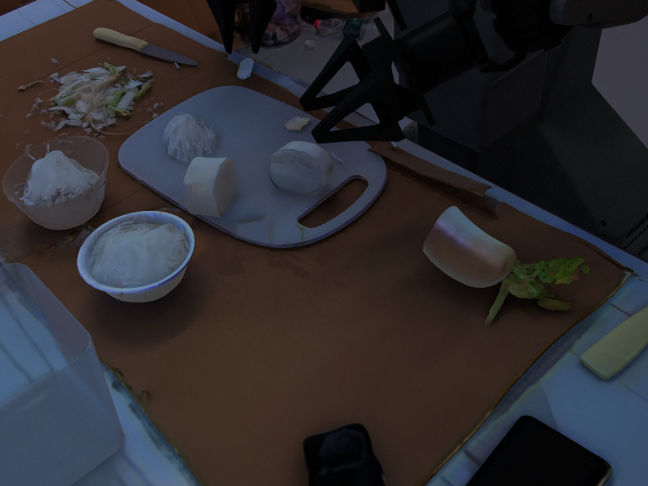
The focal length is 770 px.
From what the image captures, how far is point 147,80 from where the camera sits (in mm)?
1051

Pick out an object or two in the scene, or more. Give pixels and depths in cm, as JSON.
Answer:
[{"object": "pale tapered slab", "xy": [607, 366], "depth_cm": 65.5}, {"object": "clear plastic bin", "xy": [37, 401], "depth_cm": 52.8}, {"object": "thick white radish chunk", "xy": [296, 168], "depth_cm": 82.0}, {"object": "long brown strip", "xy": [437, 172], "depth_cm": 84.2}]

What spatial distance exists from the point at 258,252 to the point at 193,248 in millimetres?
81

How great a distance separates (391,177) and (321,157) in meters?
0.095

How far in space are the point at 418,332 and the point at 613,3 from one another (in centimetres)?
33.5

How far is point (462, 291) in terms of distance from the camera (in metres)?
0.731

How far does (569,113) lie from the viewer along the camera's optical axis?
136.4cm

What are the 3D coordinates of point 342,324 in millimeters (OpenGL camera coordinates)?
(17, -75, -711)

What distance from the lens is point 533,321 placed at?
2.280 feet

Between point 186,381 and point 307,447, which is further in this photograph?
point 186,381

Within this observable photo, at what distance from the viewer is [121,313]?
0.740 meters

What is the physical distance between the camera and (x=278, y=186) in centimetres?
84.7

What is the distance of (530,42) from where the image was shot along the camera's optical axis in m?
0.676

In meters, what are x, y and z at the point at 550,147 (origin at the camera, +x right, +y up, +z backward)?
(0.386, 0.163, -1.327)

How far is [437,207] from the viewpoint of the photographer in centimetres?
81.8

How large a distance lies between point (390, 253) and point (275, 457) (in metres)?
0.250

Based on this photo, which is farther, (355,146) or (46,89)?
(46,89)

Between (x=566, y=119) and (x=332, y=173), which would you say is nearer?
(x=332, y=173)
